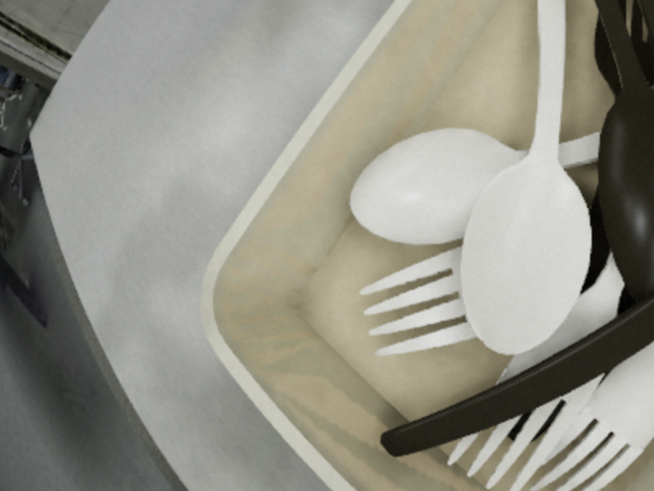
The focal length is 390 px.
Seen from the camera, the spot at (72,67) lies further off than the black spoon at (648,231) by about 213 millimetres.
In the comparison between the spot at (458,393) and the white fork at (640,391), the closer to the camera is the white fork at (640,391).
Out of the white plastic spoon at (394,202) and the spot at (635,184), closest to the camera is the spot at (635,184).
